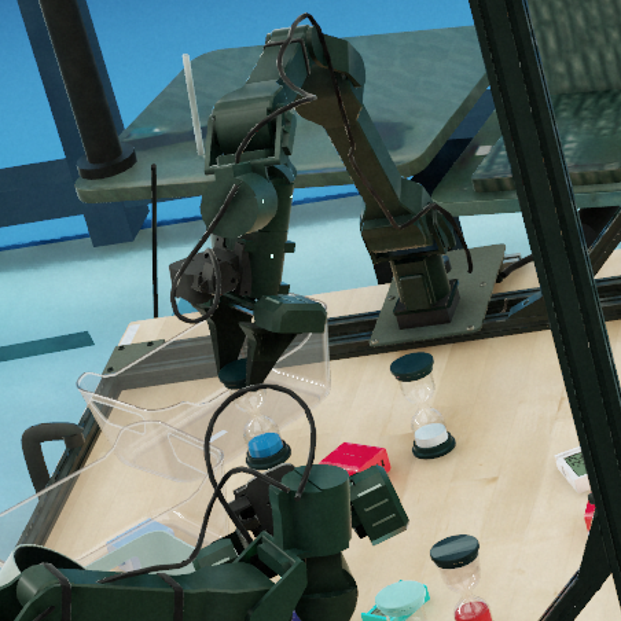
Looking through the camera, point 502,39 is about two hundred forty-six centimetres away.
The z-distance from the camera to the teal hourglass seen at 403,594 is two hundred ninety-two centimetres.
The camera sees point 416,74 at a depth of four hundred thirty-five centimetres.
